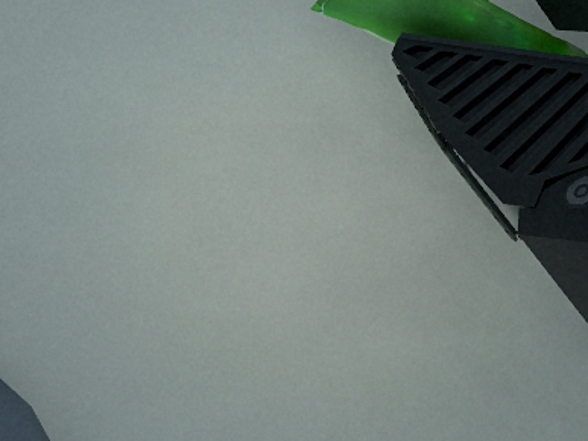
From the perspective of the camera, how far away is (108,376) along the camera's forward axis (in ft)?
1.23

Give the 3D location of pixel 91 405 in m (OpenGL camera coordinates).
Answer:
(-0.033, -0.030, -0.371)

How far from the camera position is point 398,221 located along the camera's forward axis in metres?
0.38

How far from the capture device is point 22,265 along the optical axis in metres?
0.38

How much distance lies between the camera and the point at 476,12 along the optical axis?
13.82 inches

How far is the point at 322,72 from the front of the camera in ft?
1.30

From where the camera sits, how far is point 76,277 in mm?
382

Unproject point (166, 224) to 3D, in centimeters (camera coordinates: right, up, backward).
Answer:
(-2.1, -0.1, -38.5)

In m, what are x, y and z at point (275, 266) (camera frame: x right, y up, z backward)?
(-0.003, -0.008, -0.380)

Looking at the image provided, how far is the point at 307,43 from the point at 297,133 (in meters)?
0.02

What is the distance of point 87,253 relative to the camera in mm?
384

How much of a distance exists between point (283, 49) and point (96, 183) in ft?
0.13

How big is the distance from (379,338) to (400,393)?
0.01 meters

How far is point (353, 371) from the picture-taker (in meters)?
0.37

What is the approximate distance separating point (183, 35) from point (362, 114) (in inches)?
1.40

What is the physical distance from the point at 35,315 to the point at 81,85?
4.4 centimetres

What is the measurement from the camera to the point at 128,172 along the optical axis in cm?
39.0
